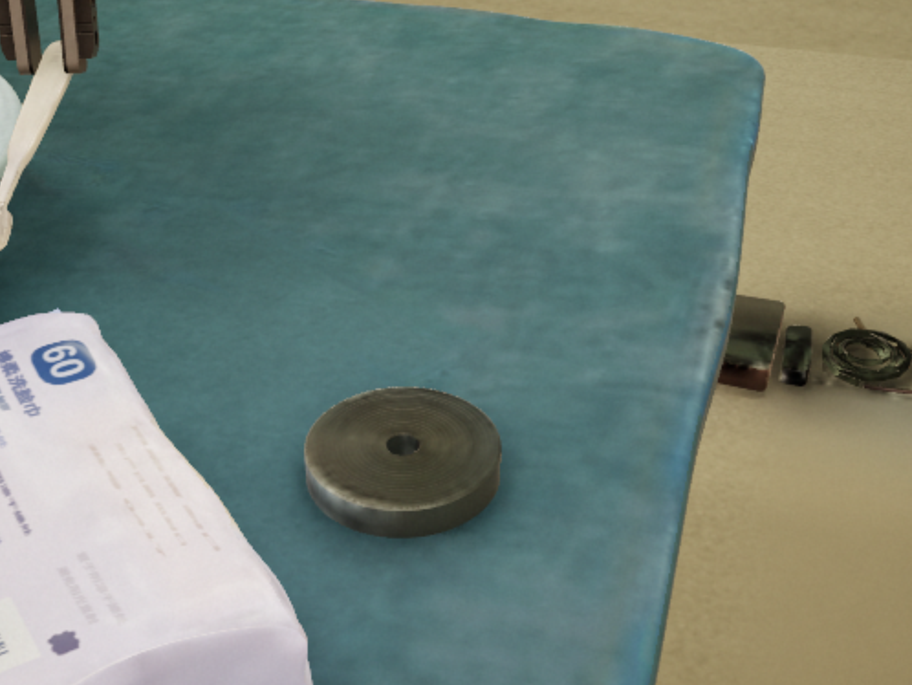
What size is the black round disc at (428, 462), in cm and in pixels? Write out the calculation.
True size ≈ 8.4 cm
Edge pixels: (306, 462), (499, 462)
Size in pixels = 499 − 306 = 193 px
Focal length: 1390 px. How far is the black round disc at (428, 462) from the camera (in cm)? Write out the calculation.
Distance from the camera = focal length × true size / size in pixels = 1390 × 8.4 / 193 = 60.5 cm
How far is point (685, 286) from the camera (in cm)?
75.0
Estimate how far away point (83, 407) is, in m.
0.540
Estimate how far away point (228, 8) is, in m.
1.057
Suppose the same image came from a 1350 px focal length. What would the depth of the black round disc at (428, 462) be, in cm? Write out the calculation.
Distance from the camera = focal length × true size / size in pixels = 1350 × 8.4 / 193 = 58.8 cm
